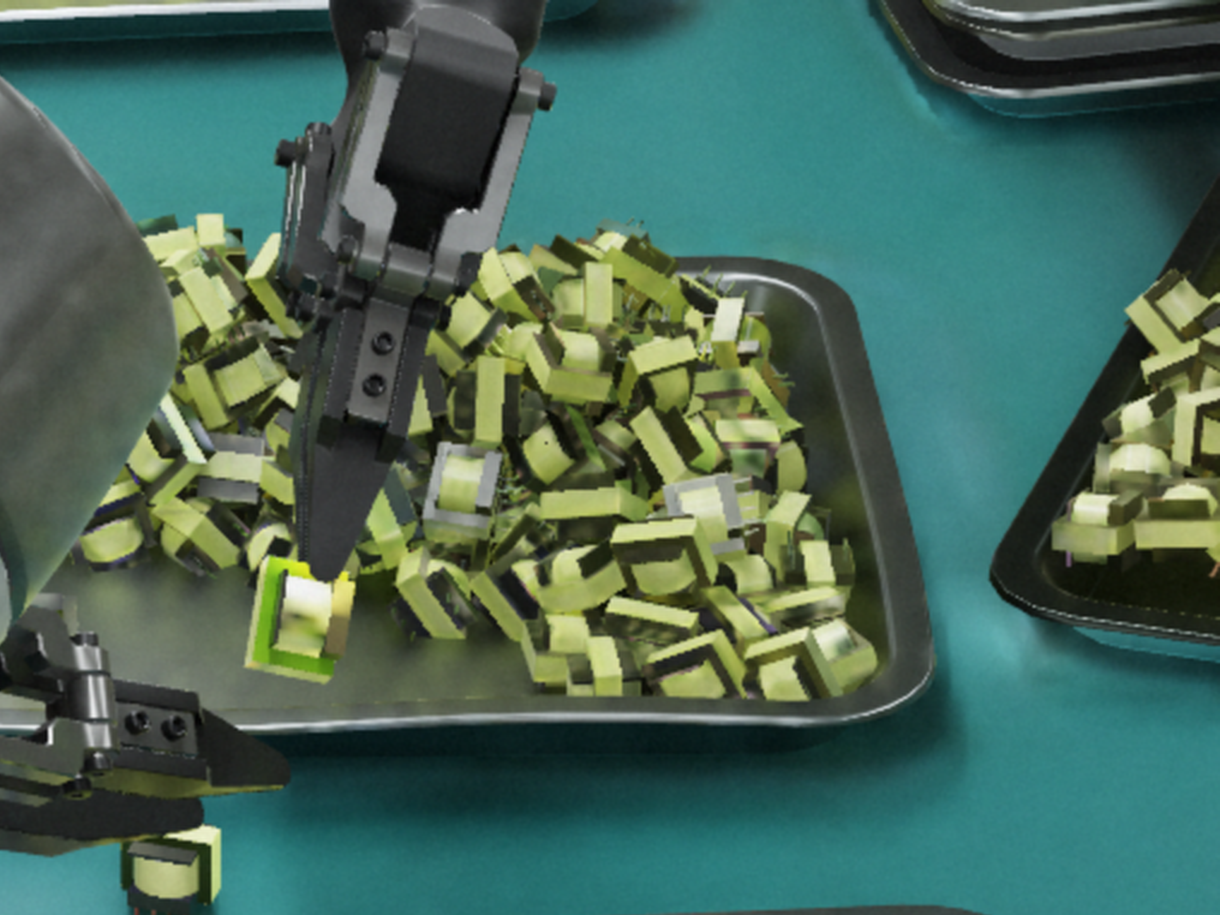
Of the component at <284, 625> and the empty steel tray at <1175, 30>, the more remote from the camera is the empty steel tray.
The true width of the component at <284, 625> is 0.02 meters.
